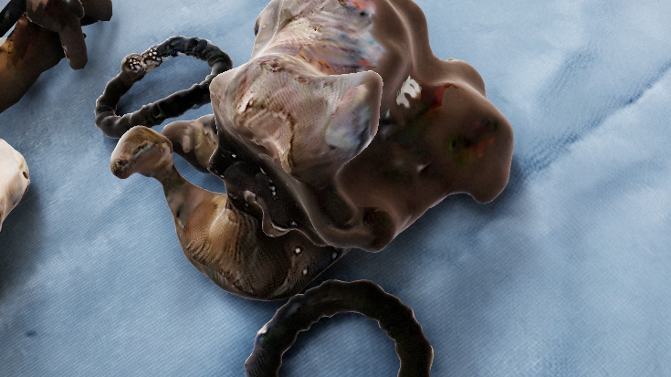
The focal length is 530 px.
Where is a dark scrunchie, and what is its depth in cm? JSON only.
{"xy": [387, 152], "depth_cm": 14.3}
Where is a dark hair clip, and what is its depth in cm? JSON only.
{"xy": [45, 26], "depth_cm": 18.6}
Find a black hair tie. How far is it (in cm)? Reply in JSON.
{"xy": [131, 73], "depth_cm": 20.0}
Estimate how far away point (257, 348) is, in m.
0.154
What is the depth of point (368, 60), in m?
0.127
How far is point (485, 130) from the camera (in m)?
0.155
